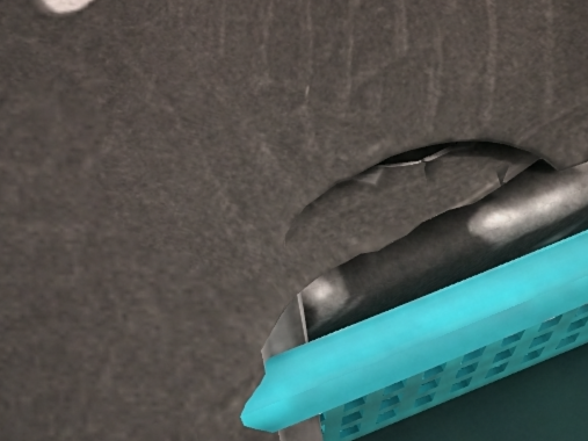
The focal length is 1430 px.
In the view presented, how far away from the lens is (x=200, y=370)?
0.910ft

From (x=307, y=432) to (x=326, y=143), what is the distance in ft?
0.200

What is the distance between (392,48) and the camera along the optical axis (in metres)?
0.311

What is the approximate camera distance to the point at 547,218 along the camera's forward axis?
0.997 feet

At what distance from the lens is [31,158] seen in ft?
0.986

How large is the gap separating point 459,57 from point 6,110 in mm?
97

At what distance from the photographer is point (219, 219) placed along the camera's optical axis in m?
0.296

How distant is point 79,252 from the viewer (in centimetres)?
29.1

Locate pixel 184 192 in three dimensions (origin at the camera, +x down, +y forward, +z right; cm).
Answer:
(-0.6, 29.9, -2.3)

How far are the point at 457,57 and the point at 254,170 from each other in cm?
5.0

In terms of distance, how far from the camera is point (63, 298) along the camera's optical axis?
0.938ft

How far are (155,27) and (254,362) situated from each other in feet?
0.271

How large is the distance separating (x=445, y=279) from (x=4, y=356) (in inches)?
3.74

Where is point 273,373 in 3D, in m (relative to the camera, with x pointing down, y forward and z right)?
(0.030, 0.281, -0.004)

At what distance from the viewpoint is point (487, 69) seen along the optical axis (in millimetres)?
306

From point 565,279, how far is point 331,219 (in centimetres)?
5.0

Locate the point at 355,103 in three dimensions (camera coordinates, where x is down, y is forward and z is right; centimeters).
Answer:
(-2.5, 30.7, 1.3)

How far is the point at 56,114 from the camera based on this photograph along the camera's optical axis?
12.03 inches
